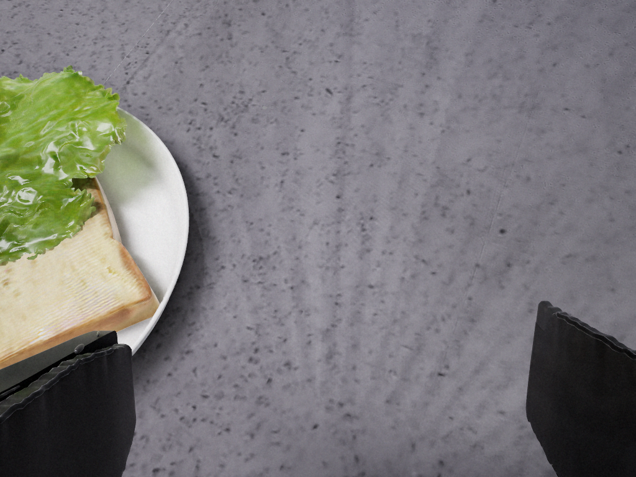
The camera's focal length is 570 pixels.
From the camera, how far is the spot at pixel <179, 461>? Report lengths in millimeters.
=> 222
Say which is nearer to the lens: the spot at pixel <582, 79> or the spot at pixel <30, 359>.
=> spot at pixel <30, 359>
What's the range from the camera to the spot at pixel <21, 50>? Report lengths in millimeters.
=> 339
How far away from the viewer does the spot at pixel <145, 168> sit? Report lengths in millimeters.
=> 288
